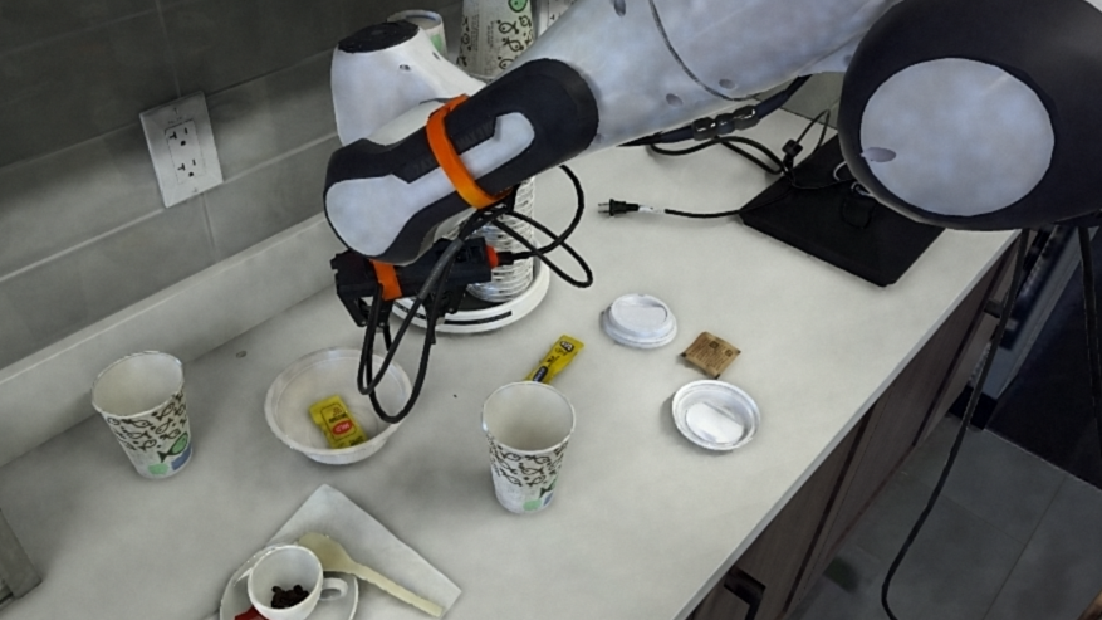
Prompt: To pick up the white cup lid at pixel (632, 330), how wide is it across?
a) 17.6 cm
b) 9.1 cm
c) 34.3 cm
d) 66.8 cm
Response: b

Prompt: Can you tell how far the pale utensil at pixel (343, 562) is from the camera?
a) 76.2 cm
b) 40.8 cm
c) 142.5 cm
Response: a

